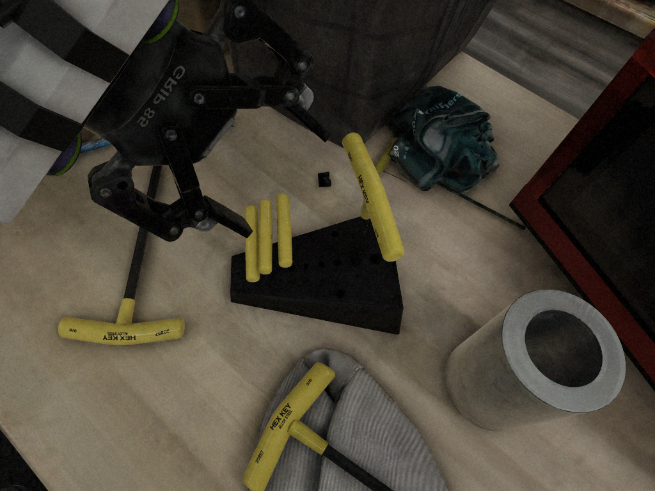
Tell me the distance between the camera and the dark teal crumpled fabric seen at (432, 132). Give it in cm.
About 57.7cm.
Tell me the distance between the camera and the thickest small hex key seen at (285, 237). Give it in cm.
About 41.3cm.
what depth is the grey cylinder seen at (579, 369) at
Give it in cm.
About 37.6cm.
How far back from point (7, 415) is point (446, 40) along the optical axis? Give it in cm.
About 12.9cm.
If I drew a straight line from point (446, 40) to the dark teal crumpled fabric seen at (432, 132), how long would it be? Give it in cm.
About 11.9cm.
